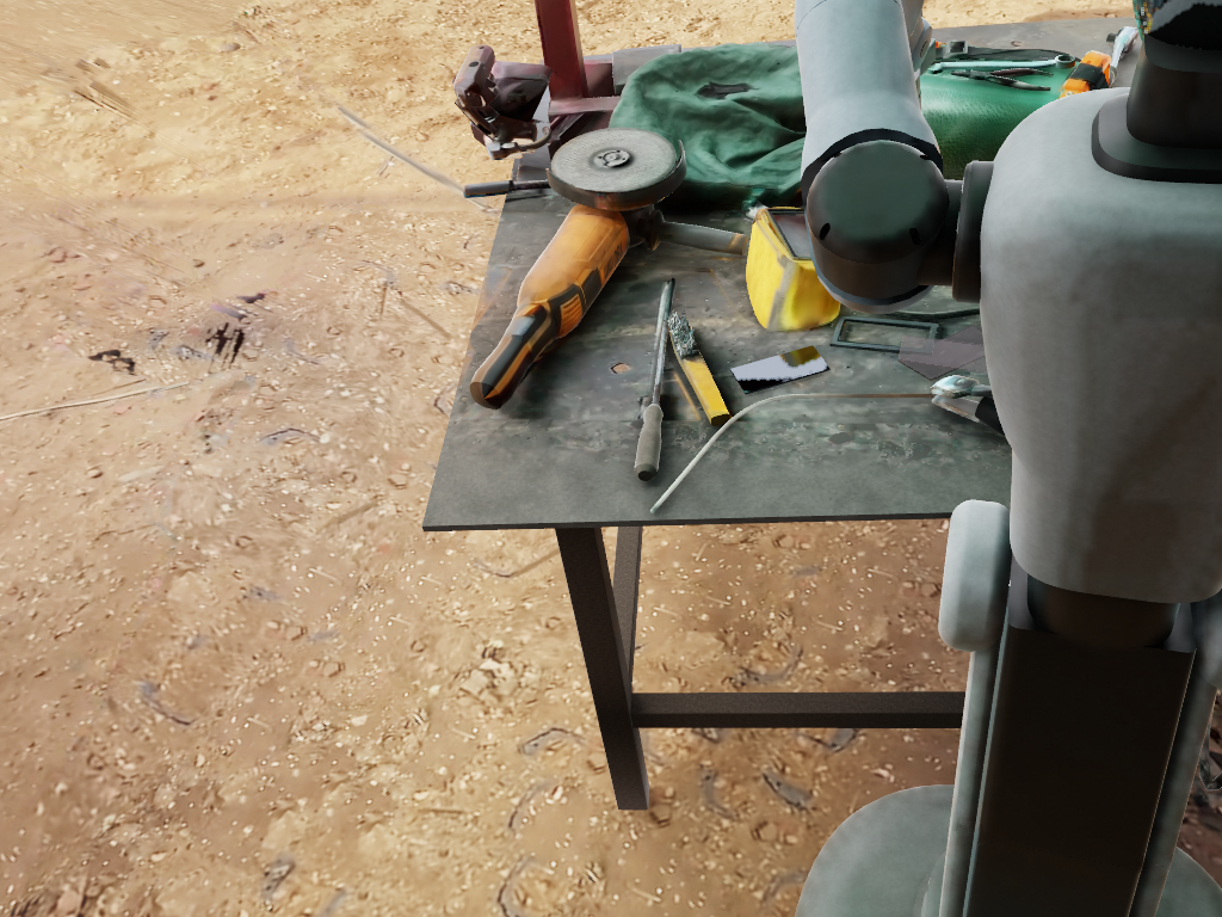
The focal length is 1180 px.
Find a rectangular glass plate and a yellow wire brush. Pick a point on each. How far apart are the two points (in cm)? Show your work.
Rectangular glass plate: pixel (773, 375), depth ≈ 142.7 cm
Yellow wire brush: pixel (702, 376), depth ≈ 142.3 cm
Difference across the image ≈ 8.7 cm
Depth difference = 142.7 - 142.3 = 0.4 cm
Straight-line distance = √(difference across the image² + depth difference²) = √(8.7² + 0.4²) = 8.7 cm
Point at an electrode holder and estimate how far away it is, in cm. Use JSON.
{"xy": [988, 414], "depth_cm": 128.3}
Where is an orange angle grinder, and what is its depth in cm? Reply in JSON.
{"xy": [646, 174], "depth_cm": 159.0}
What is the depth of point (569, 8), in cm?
173.8
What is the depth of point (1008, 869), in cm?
120.4
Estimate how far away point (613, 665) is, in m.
1.650
